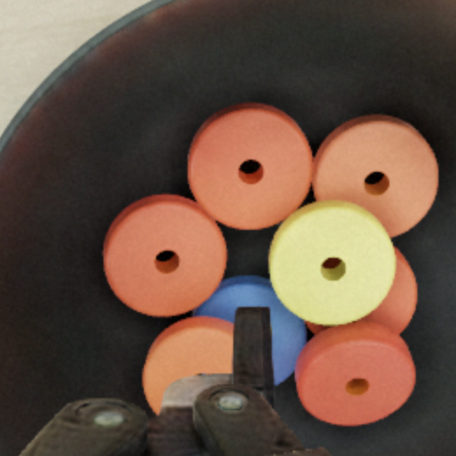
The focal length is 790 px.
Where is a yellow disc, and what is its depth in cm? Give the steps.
Pixel: (349, 283)
Edges: (303, 207), (359, 319)
Apparent span = sqrt((359 - 303)^2 + (319 - 207)^2) = 125 px
True span: about 3.8 cm
Distance from the camera = focal length * true span / apparent span = 790 * 3.8 / 125 = 24.0 cm
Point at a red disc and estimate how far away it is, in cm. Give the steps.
Pixel: (383, 370)
Edges: (296, 388), (412, 359)
Apparent span = sqrt((412 - 296)^2 + (388 - 359)^2) = 120 px
True span: about 3.6 cm
Distance from the camera = focal length * true span / apparent span = 790 * 3.6 / 120 = 23.7 cm
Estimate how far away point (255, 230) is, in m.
0.25
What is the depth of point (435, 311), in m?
0.26
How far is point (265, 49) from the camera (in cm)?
22.0
